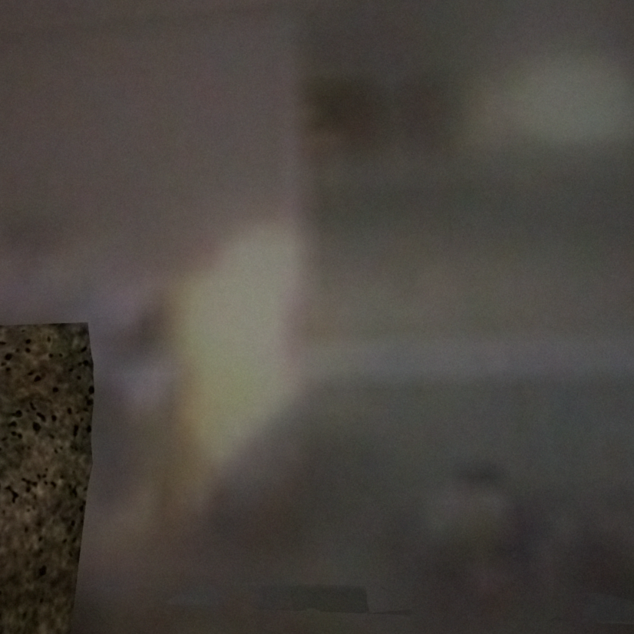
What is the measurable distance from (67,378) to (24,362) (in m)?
0.048

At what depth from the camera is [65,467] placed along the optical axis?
9.45 inches

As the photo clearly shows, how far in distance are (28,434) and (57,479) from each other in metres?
0.049

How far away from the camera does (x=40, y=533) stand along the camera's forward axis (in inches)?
8.88

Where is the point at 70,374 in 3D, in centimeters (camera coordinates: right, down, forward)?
(-22.4, 5.4, 26.2)

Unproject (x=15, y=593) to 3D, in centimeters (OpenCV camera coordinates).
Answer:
(-23.9, 22.0, 21.3)

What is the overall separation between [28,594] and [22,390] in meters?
0.162

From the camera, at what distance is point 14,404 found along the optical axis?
25.3 centimetres

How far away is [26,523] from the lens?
0.227m

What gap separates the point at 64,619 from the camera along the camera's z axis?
0.210 meters

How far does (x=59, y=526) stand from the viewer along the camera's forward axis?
227mm

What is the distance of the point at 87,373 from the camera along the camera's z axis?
0.262 metres

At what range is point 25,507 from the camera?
230mm

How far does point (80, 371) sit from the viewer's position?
26.2 centimetres

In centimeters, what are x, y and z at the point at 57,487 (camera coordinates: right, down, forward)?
(-22.0, 14.5, 23.6)
